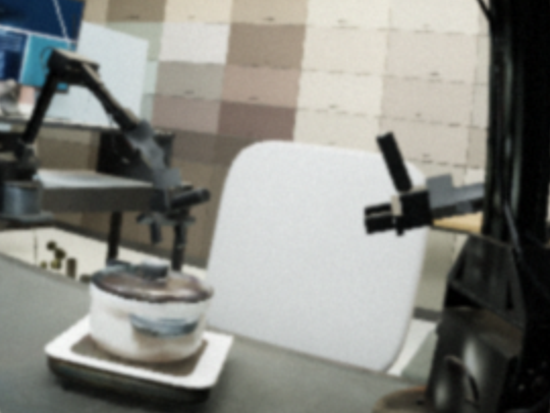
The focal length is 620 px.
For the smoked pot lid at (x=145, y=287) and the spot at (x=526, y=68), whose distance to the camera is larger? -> The more distant is the smoked pot lid at (x=145, y=287).
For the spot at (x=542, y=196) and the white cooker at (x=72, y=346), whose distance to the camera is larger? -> The more distant is the white cooker at (x=72, y=346).
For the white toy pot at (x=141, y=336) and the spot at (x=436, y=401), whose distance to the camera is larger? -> The more distant is the white toy pot at (x=141, y=336).
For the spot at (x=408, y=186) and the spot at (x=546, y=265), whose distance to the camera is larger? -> The more distant is the spot at (x=408, y=186).
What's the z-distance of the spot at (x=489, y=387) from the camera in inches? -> It's 11.5 inches away.
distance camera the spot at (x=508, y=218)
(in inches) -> 11.6 inches, roughly.
